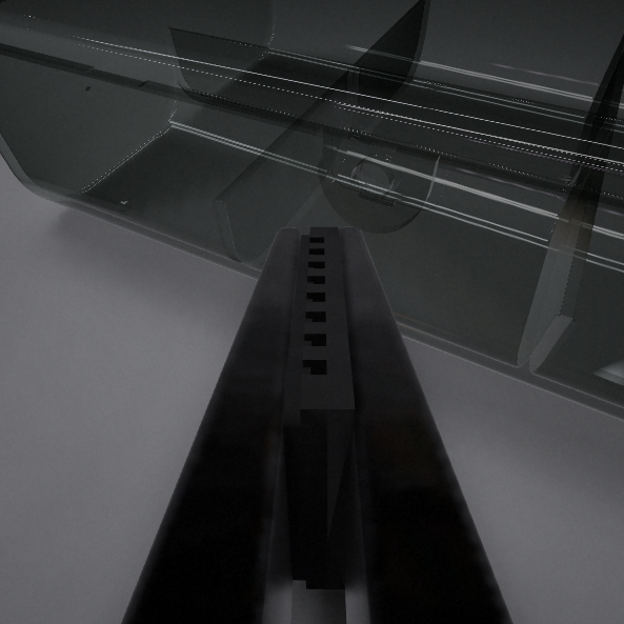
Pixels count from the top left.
Of the two, the point at 139,347 and the point at 160,616, the farther is the point at 139,347.
In this image, the depth of the point at 113,228 is roughly 4.6 inches.
Of the point at 416,534 and the point at 166,386, the camera is closer to the point at 416,534.
In the real scene, the point at 139,347 and the point at 489,539 are separated by 2.9 inches, point to point.
